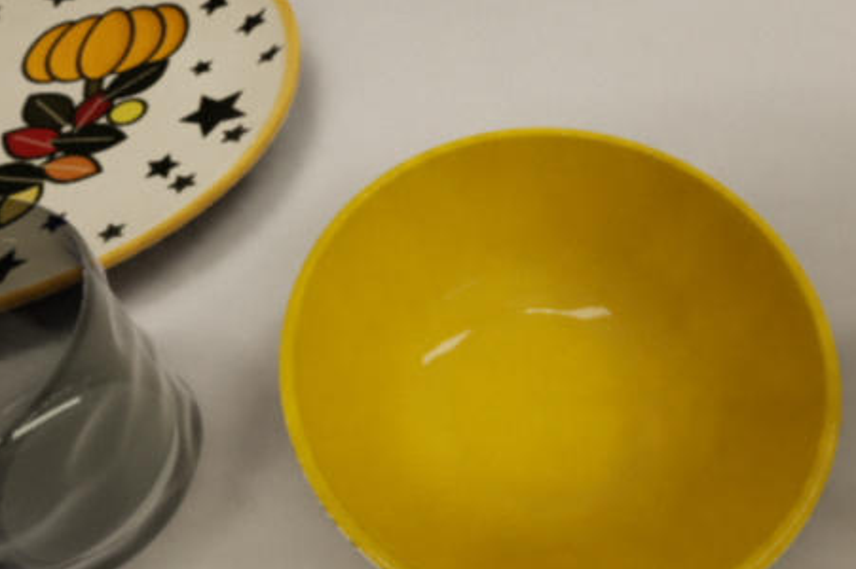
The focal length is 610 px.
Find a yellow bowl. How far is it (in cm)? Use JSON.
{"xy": [560, 361], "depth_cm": 17.9}
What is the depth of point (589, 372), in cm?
17.6
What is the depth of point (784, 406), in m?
0.133
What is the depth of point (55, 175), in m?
0.244
